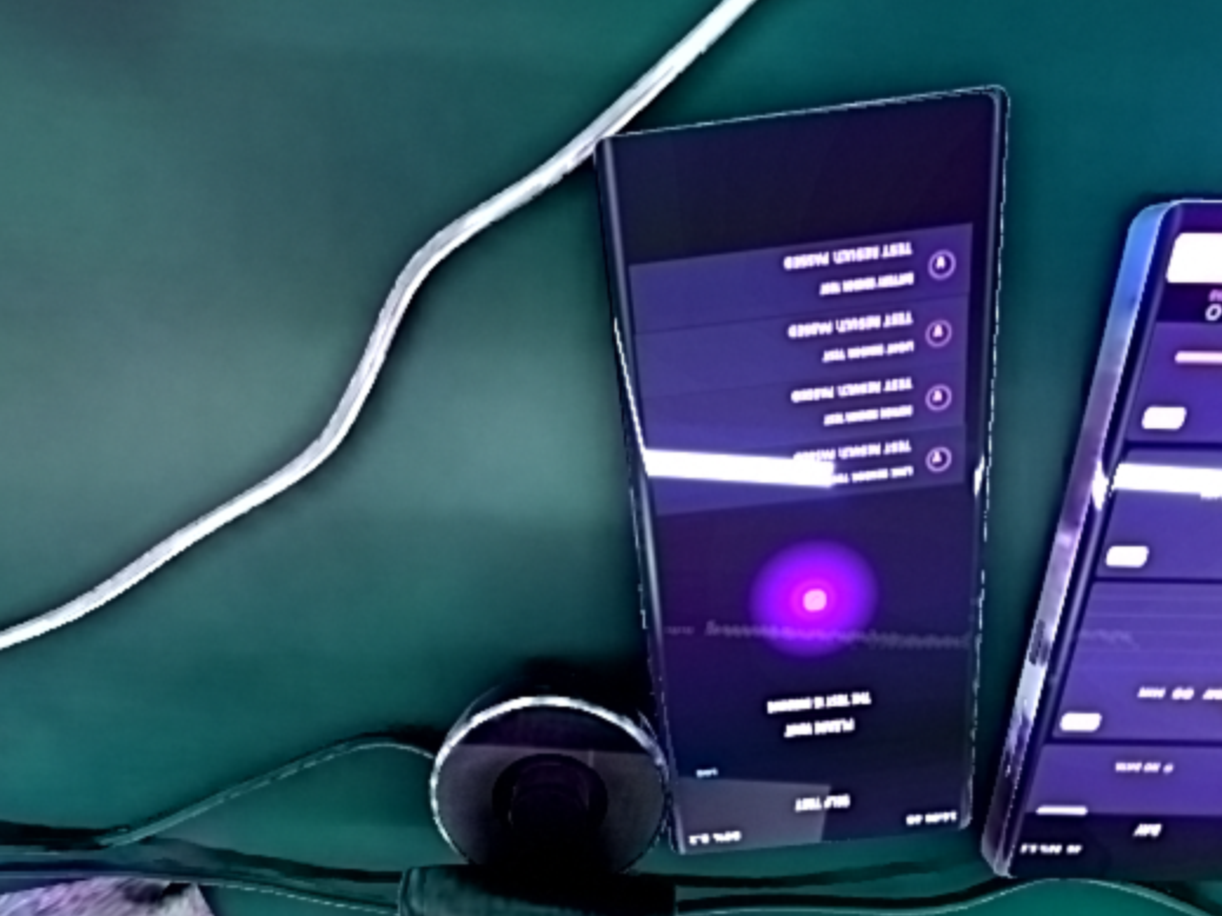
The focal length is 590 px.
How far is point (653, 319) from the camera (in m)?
0.112
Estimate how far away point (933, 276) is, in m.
0.110
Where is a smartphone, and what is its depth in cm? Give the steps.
Position in the image: (785, 660)
Opposite edges: (798, 111), (876, 838)
Size in pixels = √((876 − 798)² + (838 − 111)²) = 731 px
Real size ≈ 15.9 cm
Depth = focal length × real size ÷ size in pixels = 590 × 15.9 ÷ 731 = 12.8 cm
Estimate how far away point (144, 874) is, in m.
0.150
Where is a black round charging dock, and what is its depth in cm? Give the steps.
Position in the image: (509, 792)
Opposite edges: (431, 805), (668, 817)
Size in pixels = √((668 − 431)² + (817 − 805)²) = 237 px
Real size ≈ 5.4 cm
Depth = focal length × real size ÷ size in pixels = 590 × 5.4 ÷ 237 = 13.4 cm
